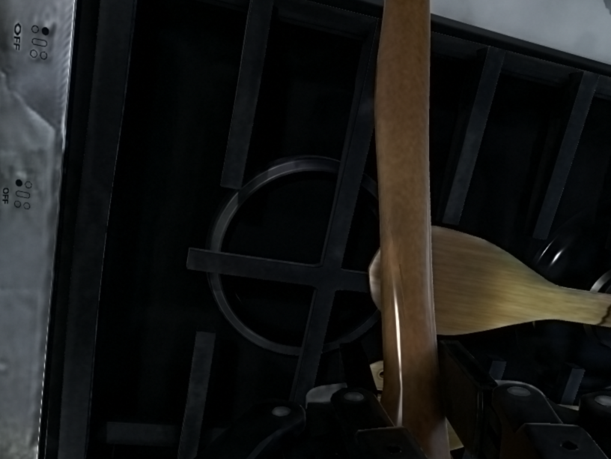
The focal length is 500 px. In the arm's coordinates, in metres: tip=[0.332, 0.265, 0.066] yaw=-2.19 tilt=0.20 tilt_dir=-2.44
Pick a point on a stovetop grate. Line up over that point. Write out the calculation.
Stovetop grate: at (266, 6)
Where the gripper would land: (318, 283)
Error right in the image ~ -0.023 m
Error up in the image ~ 0.132 m
Image right, in the arm's axes = (cos(yaw), sin(yaw)) = (cos(-2.19), sin(-2.19)) = (-0.580, -0.814)
Image up, in the arm's axes = (-sin(yaw), cos(yaw)) = (0.814, -0.580)
Move = error right * image right + error up * image up = -0.023 * (-0.580, -0.814) + 0.132 * (0.814, -0.580) = (0.121, -0.058) m
New position = tip + move = (0.332, 0.265) + (0.121, -0.058) = (0.453, 0.207) m
Distance to move = sqrt(0.121**2 + (-0.058)**2) = 0.134 m
Lined up before the move (within 0.02 m)? 0.134 >= 0.02, so no
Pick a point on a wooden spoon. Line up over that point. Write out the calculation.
Wooden spoon: at (466, 270)
Where the gripper would land: (318, 283)
Error right in the image ~ 0.081 m
Error up in the image ~ 0.001 m
Image right, in the arm's axes = (cos(yaw), sin(yaw)) = (cos(-2.19), sin(-2.19)) = (-0.580, -0.814)
Image up, in the arm's axes = (-sin(yaw), cos(yaw)) = (0.814, -0.580)
Move = error right * image right + error up * image up = 0.081 * (-0.580, -0.814) + 0.001 * (0.814, -0.580) = (-0.046, -0.067) m
New position = tip + move = (0.332, 0.265) + (-0.046, -0.067) = (0.286, 0.198) m
Distance to move = sqrt((-0.046)**2 + (-0.067)**2) = 0.081 m
Lined up before the move (within 0.02 m)? 0.081 >= 0.02, so no
